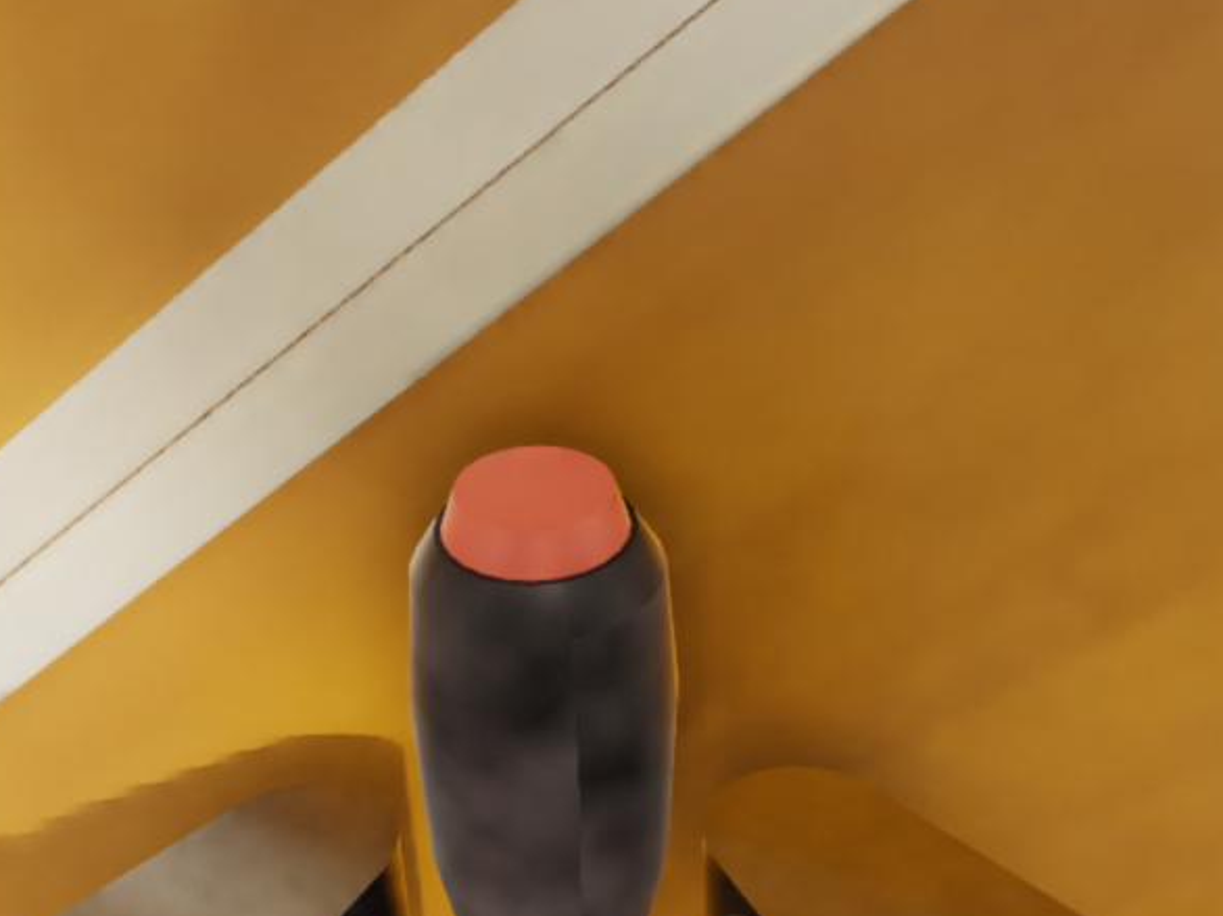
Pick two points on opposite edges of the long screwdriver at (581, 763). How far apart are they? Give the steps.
True size: about 2.4 cm
Endpoints: (417, 763), (673, 763)
Apparent size = 673 - 417 = 256 px
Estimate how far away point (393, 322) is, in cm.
13.1
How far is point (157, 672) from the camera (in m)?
0.15
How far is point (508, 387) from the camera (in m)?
0.14
